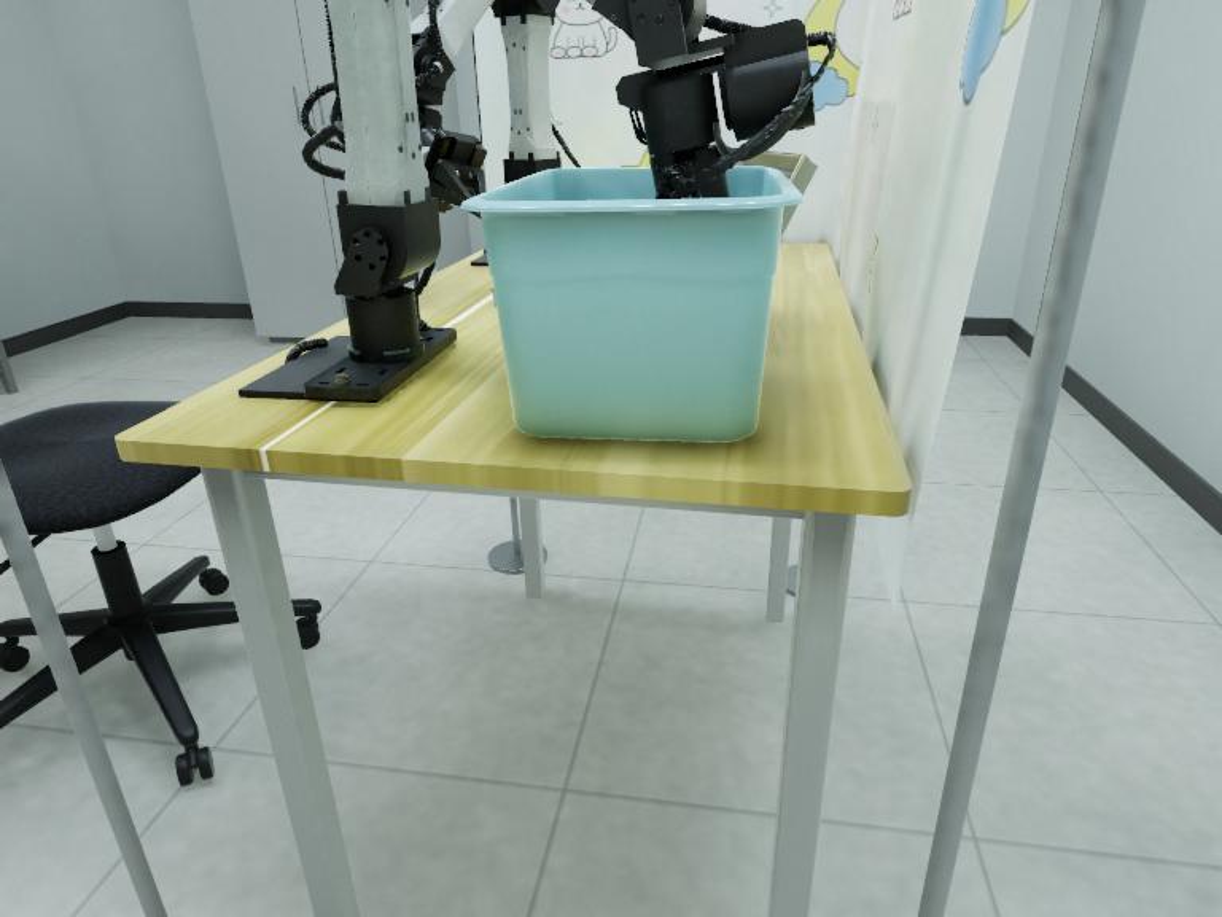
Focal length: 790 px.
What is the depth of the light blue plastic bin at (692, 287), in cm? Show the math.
Real size ~ 18.7 cm
Edges: (496, 306), (771, 303)
Apparent size = sqrt((771 - 496)**2 + (306 - 303)**2) = 275 px
Distance from the camera = focal length * real size / apparent size = 790 * 18.7 / 275 = 53.7 cm
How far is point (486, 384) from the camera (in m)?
0.709
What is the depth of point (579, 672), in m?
1.479
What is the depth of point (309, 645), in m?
1.555
